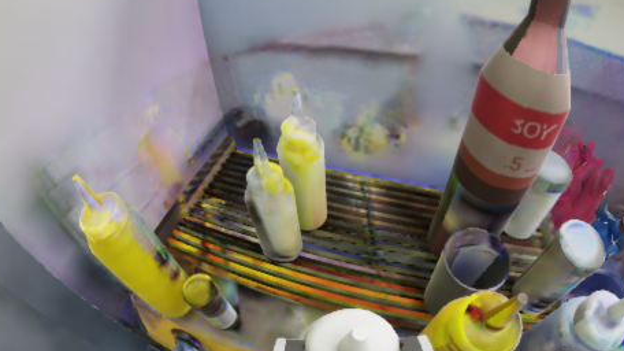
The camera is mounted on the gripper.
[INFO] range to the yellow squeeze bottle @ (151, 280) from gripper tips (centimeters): 22
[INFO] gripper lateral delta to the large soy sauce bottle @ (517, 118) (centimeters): 13 right
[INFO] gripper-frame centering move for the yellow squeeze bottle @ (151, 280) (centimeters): 19 left / 3 down
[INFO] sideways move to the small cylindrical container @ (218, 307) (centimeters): 13 left
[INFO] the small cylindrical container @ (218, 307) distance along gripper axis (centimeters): 12
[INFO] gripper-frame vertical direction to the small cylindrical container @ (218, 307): down
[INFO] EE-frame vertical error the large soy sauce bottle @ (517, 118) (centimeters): 12 up
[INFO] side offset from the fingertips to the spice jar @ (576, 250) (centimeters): 23 right
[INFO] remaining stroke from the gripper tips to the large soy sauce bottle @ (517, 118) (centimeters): 7
